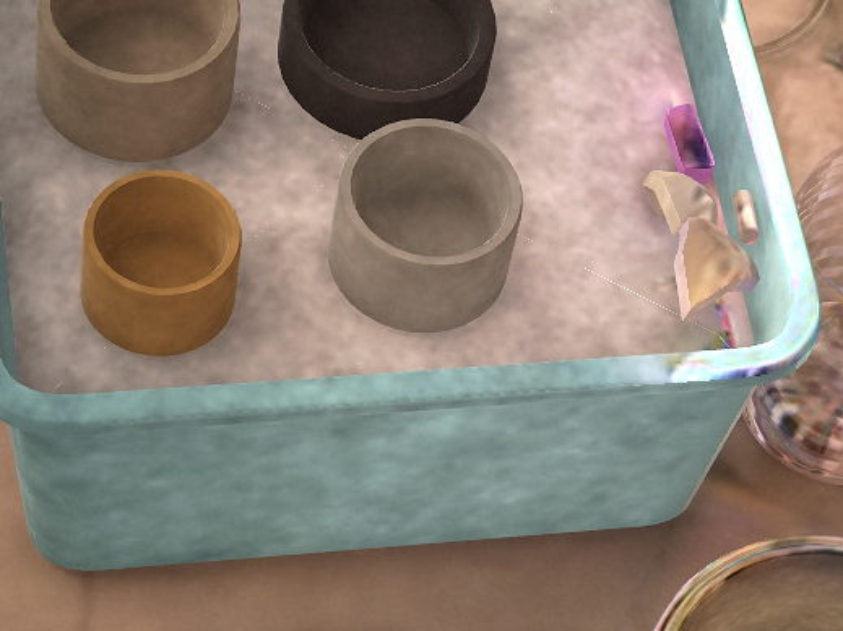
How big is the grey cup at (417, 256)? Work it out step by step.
Actual size ≈ 8.3 cm
Edges: (403, 330), (445, 122)
Size in the image = sqrt((445 - 403)^2 + (330 - 122)^2) = 212 px
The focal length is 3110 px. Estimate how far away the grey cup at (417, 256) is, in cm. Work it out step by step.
Distance from the camera = focal length * actual size / size in the image = 3110 * 8.3 / 212 = 121.8 cm
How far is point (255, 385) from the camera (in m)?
1.158
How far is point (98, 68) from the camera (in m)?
1.198
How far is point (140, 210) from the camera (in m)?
1.200
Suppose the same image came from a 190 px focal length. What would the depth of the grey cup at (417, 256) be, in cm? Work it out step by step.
Distance from the camera = focal length * actual size / size in the image = 190 * 8.3 / 212 = 7.4 cm
